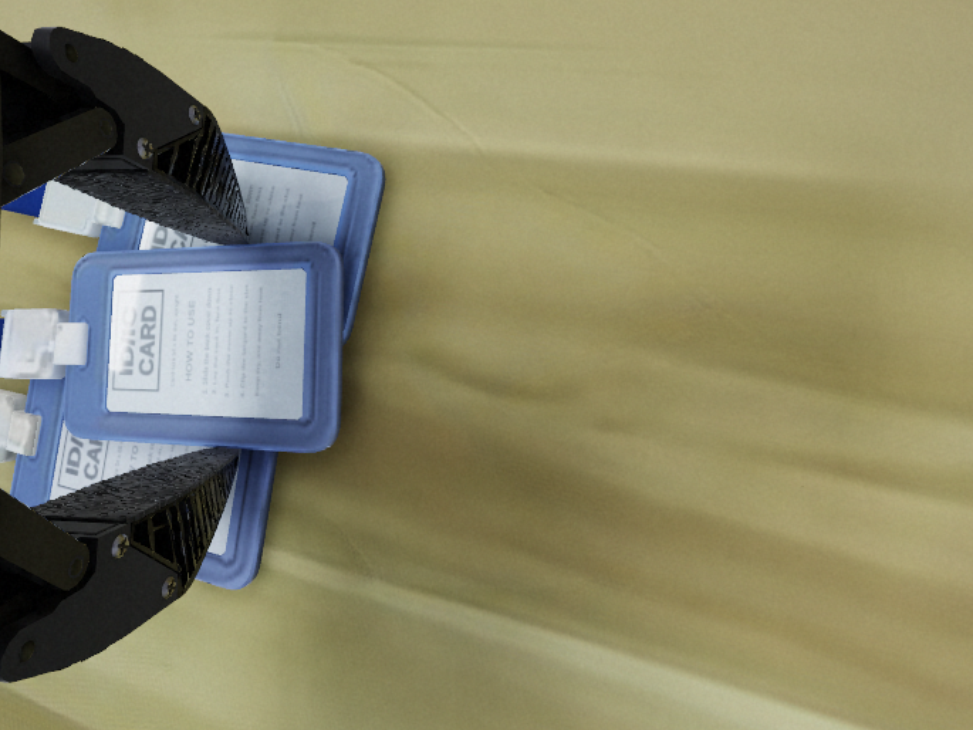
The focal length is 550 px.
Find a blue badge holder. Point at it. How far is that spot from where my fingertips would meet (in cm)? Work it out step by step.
Where the fingertips would meet: pixel (240, 345), depth ≈ 19.8 cm
Blue badge holder: pixel (263, 328), depth ≈ 18.4 cm
Forward = object depth - fingertip depth = 18.4 - 19.8 = -1.4 cm
Right of the fingertips ≈ 1.3 cm
Down from the fingertips ≈ -0.7 cm
Distance = sqrt(forward^2 + right^2 + down^2) = sqrt((-1.4)^2 + 1.3^2 + (-0.7)^2) = 2.0 cm
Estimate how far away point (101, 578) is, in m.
0.11
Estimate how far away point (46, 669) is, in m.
0.10
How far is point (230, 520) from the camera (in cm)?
18.7
